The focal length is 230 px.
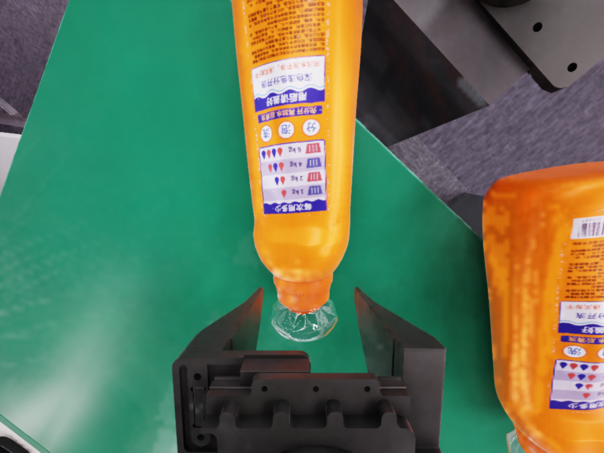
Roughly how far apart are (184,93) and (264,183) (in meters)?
0.140

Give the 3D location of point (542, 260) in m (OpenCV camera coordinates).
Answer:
(0.161, 0.023, 0.152)

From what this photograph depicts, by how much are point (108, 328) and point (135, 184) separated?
221mm

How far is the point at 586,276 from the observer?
0.145 metres

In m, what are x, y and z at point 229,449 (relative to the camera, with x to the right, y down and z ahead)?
(-0.027, 0.084, 0.085)

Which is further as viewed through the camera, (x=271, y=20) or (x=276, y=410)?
(x=271, y=20)

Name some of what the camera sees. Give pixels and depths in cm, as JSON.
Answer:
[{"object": "orange bottle", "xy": [280, 79], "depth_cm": 14.4}]

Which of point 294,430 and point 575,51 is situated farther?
point 575,51

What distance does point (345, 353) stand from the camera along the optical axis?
0.270m

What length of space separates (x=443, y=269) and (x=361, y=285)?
0.082 metres

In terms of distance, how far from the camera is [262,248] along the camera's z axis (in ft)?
0.593

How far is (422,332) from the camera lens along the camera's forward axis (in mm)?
118

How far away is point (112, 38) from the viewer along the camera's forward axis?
221 millimetres

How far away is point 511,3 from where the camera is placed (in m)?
0.164

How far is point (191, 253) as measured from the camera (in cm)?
26.9

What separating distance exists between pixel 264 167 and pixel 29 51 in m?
1.626

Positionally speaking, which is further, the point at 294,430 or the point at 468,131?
the point at 468,131

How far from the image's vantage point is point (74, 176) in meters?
0.268
